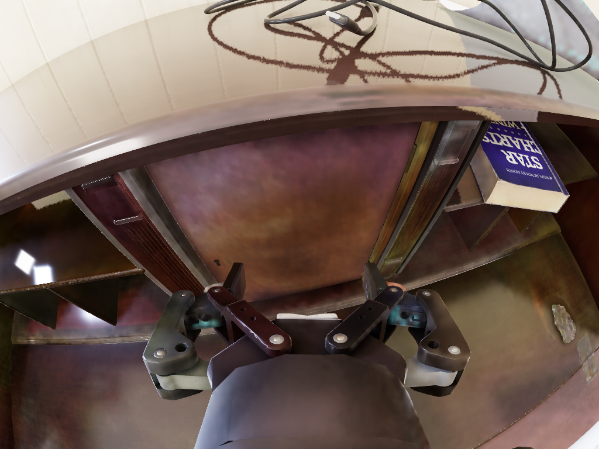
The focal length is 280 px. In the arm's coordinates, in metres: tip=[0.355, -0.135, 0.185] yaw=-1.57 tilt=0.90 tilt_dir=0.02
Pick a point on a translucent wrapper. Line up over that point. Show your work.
Translucent wrapper: pixel (565, 323)
Where the gripper would land: (304, 310)
Error right in the image ≈ 0.389 m
Error up in the image ≈ -0.062 m
Image right, in the arm's axes = (cos(yaw), sin(yaw)) = (cos(-1.57), sin(-1.57)) = (0.001, -1.000)
Image up, in the arm's axes = (-sin(yaw), cos(yaw)) = (1.000, 0.001)
Move = error right × image right + error up × image up = 0.389 × (0.001, -1.000) + (-0.062) × (1.000, 0.001) = (-0.062, -0.389) m
New position = tip + move = (0.355, -0.135) + (-0.062, -0.389) = (0.293, -0.524) m
Length of the move = √((-0.062)² + (-0.389)²) = 0.394 m
Lined up before moving (within 0.02 m)? 0.394 ≥ 0.02, so no
